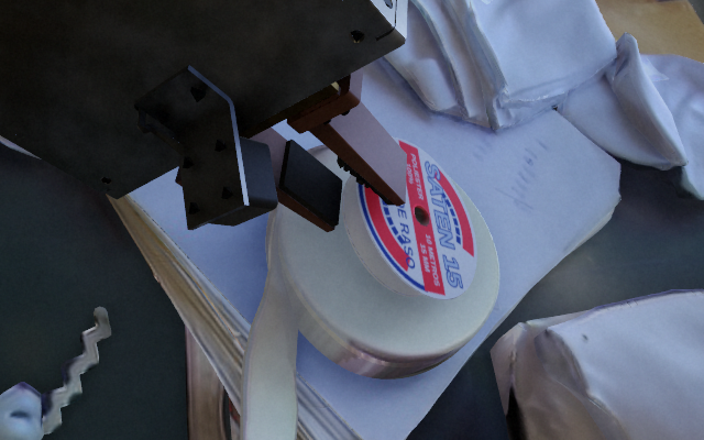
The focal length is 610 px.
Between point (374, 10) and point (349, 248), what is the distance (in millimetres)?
150

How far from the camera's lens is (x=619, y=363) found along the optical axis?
29.3 centimetres

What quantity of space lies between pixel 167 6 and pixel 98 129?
0.065m

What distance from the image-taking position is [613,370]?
0.941ft

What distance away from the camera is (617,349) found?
300 millimetres

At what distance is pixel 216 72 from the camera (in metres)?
0.186

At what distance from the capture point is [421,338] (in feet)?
0.929

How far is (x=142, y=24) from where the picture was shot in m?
0.173

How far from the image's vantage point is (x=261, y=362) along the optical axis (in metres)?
0.257

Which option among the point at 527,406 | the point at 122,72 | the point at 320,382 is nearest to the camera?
the point at 122,72

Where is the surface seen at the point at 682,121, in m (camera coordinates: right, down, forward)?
(0.274, -0.082, 0.505)

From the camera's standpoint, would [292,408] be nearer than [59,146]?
No

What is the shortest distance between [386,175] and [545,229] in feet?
0.607

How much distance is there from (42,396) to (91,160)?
10.4 centimetres

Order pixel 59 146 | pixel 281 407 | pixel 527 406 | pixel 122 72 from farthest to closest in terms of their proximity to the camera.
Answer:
1. pixel 527 406
2. pixel 281 407
3. pixel 59 146
4. pixel 122 72

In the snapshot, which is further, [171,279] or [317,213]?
[171,279]

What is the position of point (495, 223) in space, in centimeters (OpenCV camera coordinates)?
(8.9, 0.2, 37.7)

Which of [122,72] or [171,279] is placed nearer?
[122,72]

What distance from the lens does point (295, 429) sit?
25.7 centimetres

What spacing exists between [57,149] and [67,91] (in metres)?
0.034

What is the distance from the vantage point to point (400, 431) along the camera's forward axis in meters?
0.279

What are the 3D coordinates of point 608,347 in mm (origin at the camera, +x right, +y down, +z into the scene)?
(126, 62, 298)

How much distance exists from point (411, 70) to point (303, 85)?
22.5cm
